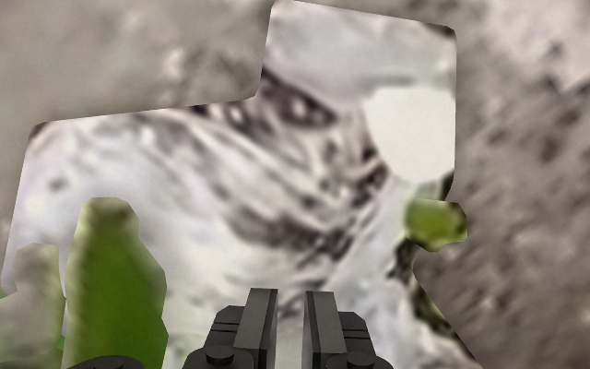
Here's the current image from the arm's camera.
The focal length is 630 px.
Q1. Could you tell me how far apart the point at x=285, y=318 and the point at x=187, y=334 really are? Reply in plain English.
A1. It comes to 29 mm.

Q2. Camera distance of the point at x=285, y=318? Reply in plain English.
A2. 160 mm.

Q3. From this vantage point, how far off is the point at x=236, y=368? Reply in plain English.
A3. I'd say 109 mm.

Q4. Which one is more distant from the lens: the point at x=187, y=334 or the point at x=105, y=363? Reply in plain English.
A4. The point at x=187, y=334 is the farther one.

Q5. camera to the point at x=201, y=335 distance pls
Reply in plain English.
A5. That's 168 mm.

